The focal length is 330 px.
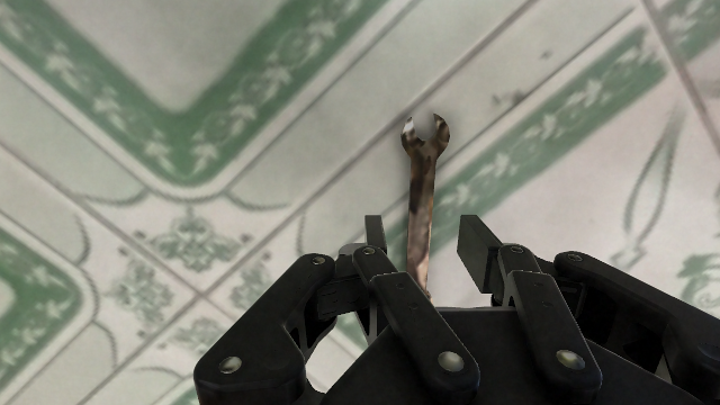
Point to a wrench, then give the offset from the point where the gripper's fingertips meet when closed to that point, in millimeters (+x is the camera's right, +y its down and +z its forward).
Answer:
(421, 246), offset (6, 12, 27)

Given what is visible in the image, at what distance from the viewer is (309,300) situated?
0.116 m

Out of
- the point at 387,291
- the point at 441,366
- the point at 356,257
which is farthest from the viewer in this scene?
the point at 356,257

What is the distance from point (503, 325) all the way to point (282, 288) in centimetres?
6.4

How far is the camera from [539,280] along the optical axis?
0.097m

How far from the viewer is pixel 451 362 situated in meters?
0.068

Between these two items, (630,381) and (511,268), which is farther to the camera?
(511,268)

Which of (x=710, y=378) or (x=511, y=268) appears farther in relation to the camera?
(x=511, y=268)

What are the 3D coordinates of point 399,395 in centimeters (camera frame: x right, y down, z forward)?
(0.8, 4.1, 6.9)

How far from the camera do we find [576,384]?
0.214 ft

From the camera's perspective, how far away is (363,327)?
0.116 m

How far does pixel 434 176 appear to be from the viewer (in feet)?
0.598

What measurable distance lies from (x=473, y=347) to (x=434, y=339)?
14 millimetres

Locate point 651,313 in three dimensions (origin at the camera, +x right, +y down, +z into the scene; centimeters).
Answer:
(8.3, 3.1, 9.3)

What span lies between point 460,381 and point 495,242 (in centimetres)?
8.1

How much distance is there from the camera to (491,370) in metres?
0.075

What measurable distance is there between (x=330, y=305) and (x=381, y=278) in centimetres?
2.9

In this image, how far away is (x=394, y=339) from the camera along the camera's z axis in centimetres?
8.4
